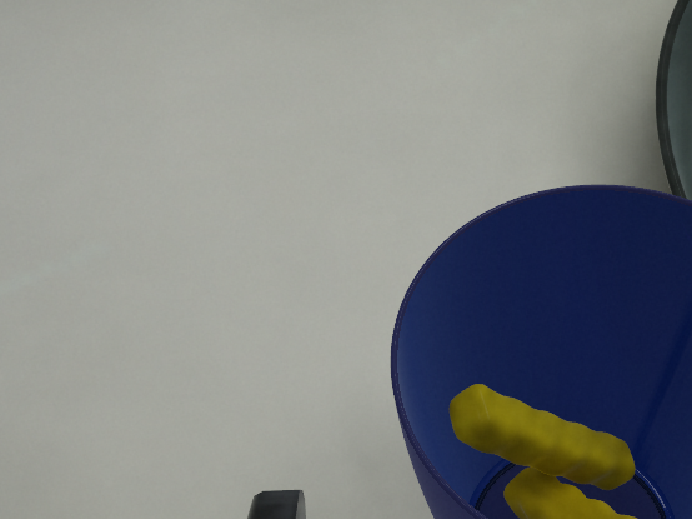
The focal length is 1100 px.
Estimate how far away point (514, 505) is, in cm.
25.0
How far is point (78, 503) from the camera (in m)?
0.262
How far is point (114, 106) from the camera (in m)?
0.334
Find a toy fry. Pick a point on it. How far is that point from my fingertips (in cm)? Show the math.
Where the fingertips would meet: at (581, 500), depth: about 17.3 cm
Toy fry: at (603, 452), depth: about 24.7 cm
Forward = object depth - fingertip depth = 24.7 - 17.3 = 7.4 cm
Right of the fingertips: about 1.5 cm
Down from the fingertips: about 0.0 cm
Total distance = sqrt(forward^2 + right^2 + down^2) = sqrt(7.4^2 + 1.5^2 + 0.0^2) = 7.6 cm
